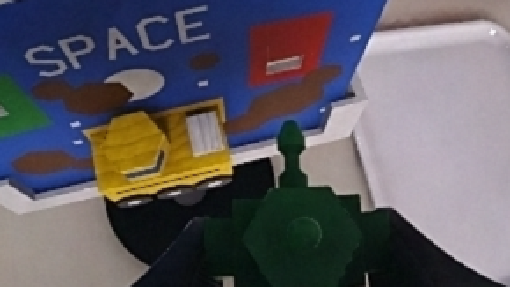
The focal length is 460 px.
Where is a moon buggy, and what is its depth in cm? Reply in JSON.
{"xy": [173, 150], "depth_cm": 20.2}
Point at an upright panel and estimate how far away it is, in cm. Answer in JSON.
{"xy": [18, 58], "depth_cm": 13.6}
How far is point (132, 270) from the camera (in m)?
0.326
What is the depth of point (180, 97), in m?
0.198
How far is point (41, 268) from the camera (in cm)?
32.0
